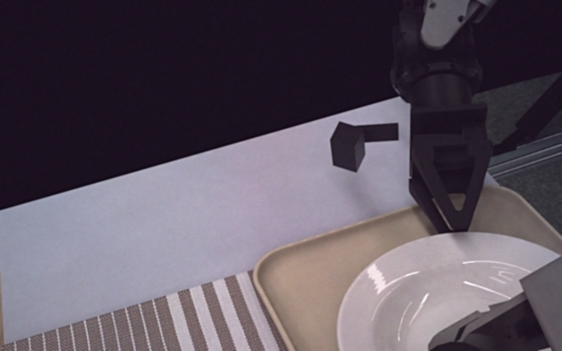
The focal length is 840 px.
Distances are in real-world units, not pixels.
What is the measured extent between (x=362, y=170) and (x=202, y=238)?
7.29 inches

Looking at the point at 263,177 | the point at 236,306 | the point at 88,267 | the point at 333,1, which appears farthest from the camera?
the point at 333,1

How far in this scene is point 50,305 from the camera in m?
0.783

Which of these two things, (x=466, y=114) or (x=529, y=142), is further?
(x=529, y=142)

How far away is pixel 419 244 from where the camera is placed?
721mm

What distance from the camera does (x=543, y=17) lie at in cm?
215.9

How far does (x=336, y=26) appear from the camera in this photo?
200.0cm

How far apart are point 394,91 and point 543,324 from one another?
1813 mm

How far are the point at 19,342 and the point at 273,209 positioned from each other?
0.273 meters

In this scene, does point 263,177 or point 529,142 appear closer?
point 263,177

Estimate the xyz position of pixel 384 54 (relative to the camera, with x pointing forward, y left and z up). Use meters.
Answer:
(2.087, -0.256, 0.300)

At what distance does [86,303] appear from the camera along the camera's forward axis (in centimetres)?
77.9

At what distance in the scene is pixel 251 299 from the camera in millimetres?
752

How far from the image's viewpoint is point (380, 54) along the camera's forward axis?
81.98 inches

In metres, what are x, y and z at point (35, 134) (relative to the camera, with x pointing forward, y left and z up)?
(1.857, 0.540, 0.090)

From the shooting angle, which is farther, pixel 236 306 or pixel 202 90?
pixel 202 90

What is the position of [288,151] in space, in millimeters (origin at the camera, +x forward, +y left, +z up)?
(933, -9, 27)

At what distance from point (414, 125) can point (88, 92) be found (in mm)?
1265

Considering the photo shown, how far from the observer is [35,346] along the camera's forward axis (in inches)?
29.10

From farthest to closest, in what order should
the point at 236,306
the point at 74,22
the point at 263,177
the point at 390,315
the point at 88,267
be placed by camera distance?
the point at 74,22
the point at 263,177
the point at 88,267
the point at 236,306
the point at 390,315

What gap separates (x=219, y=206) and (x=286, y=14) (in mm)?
1146

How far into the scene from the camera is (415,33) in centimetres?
80.2

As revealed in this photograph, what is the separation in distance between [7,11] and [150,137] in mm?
458
